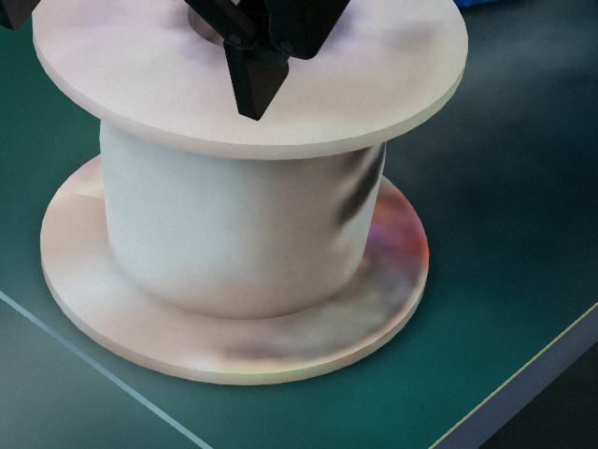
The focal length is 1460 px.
I need the actual distance from point (291, 401) to point (117, 252), not the on-screen one.
(A) 139mm
(B) 202mm
(C) 96mm
Answer:
C
How far is it from point (16, 441) over to point (348, 168)?
(A) 157mm
(B) 54mm
(C) 92mm
Answer:
A
Report the depth value at point (117, 252).
(A) 96mm
(B) 322mm
(C) 176mm
(D) 590mm
Answer:
D
Report the depth value at point (348, 168).
(A) 547mm
(B) 2360mm
(C) 263mm
(D) 1136mm
Answer:
A
i need the depth for point (291, 401)
(A) 555mm
(B) 270mm
Answer:
A
How far from the camera would you say point (19, 369) is?
(A) 125mm
(B) 339mm
(C) 206mm
(D) 557mm
Answer:
D
Tell me how far into the scene point (393, 406) sits, measured from the camera.
(A) 329mm
(B) 558mm
Answer:
B
How far does point (19, 369) sit from point (274, 351)?
(A) 97mm
(B) 55mm
Answer:
A
